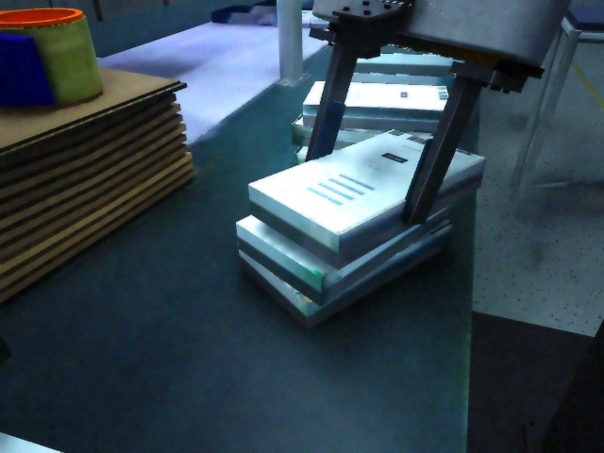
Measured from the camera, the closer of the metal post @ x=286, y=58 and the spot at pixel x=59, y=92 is the spot at pixel x=59, y=92.
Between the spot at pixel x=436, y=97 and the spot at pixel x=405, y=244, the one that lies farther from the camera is the spot at pixel x=436, y=97.
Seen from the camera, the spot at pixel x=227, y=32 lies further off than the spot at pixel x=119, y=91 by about 80cm.
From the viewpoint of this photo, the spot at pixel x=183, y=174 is 47cm away.
